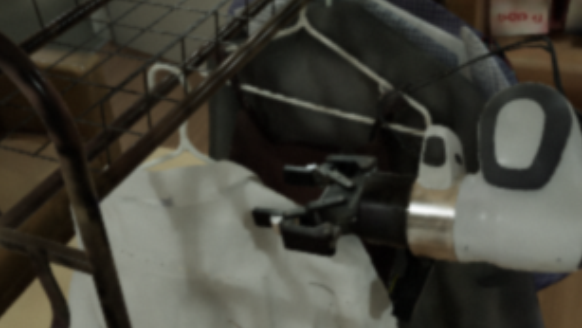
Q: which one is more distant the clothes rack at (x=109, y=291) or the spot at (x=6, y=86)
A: Out of the clothes rack at (x=109, y=291) and the spot at (x=6, y=86), the one further from the camera is the spot at (x=6, y=86).
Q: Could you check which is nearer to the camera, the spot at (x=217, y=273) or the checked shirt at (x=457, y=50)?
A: Between the spot at (x=217, y=273) and the checked shirt at (x=457, y=50), the lens is nearest to the spot at (x=217, y=273).
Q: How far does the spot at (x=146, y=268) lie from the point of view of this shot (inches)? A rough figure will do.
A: The camera is separated from the spot at (x=146, y=268) by 42 in.
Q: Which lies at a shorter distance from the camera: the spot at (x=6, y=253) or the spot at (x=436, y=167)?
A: Of the two, the spot at (x=6, y=253) and the spot at (x=436, y=167), the one nearest the camera is the spot at (x=436, y=167).
